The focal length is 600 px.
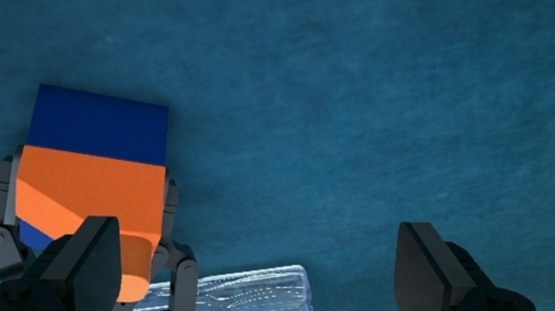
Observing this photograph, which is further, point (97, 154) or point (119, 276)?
point (97, 154)

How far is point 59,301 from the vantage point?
0.103 metres

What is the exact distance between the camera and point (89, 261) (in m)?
0.124

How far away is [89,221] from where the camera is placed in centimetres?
14.2

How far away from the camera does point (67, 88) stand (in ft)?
0.951

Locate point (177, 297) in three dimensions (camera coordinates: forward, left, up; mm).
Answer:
(324, 55, -78)

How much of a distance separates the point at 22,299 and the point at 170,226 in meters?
0.217

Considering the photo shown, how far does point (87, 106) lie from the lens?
0.287 meters

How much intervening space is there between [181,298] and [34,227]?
88 mm

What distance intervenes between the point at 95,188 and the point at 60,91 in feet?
0.190

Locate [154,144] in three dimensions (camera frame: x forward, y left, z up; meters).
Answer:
(0.288, 0.060, 0.006)

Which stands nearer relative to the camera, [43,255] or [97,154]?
[43,255]

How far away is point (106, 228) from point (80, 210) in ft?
0.405

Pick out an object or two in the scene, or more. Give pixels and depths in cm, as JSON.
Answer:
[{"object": "clear plastic water bottle", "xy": [275, 300], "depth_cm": 42.4}]

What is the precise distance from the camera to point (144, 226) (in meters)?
0.259

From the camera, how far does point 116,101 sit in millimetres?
296

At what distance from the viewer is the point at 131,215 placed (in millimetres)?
260

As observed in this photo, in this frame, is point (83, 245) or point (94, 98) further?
point (94, 98)
